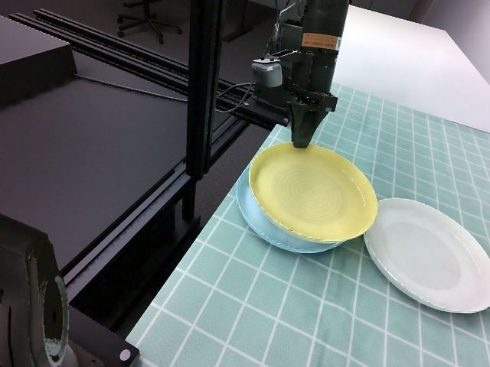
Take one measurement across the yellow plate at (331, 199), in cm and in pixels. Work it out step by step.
Actual span ≈ 18.5 cm
Edges: (251, 163), (373, 223)
Span in pixels = √((373 - 251)² + (223 - 163)²) = 136 px
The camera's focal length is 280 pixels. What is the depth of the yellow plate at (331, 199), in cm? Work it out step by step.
Distance from the camera = focal length · actual span / span in pixels = 280 · 18.5 / 136 = 38.1 cm
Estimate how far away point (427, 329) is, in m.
0.339
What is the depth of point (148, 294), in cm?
85.6
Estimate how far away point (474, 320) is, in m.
0.357
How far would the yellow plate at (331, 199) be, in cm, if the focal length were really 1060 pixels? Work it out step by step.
Distance from the camera = focal length · actual span / span in pixels = 1060 · 18.5 / 136 = 144.2 cm
